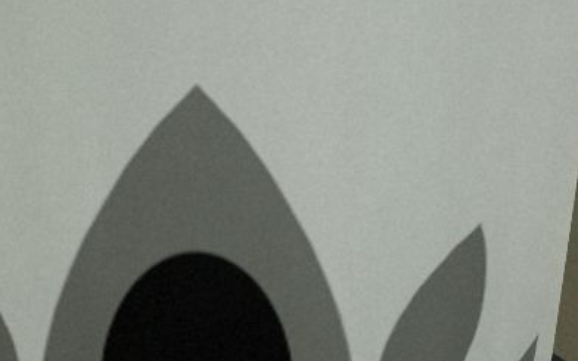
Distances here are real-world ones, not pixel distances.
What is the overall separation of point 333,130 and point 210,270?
0.54 inches

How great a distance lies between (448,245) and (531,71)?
0.015 meters

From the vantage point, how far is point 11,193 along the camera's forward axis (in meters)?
0.062

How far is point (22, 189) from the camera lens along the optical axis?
2.41 inches

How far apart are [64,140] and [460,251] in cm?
3.1

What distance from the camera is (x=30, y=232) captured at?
0.062 m

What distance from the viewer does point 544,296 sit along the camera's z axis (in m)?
0.078

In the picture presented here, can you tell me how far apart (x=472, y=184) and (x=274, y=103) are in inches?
0.68

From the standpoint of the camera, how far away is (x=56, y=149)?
6.0 cm

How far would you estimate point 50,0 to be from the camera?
0.057 metres

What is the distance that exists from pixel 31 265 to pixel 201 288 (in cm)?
1.3

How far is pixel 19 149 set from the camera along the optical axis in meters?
0.060

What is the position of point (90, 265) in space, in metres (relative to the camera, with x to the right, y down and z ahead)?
(-0.015, 0.006, 0.062)

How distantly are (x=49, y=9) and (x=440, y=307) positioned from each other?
37 millimetres

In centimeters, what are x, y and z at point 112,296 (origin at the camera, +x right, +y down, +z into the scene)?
(-1.3, 0.9, 6.3)

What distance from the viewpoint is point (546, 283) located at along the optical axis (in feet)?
0.254

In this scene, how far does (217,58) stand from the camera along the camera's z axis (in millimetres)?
58

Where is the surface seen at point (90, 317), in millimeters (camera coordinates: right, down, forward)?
(-15, 10, 64)
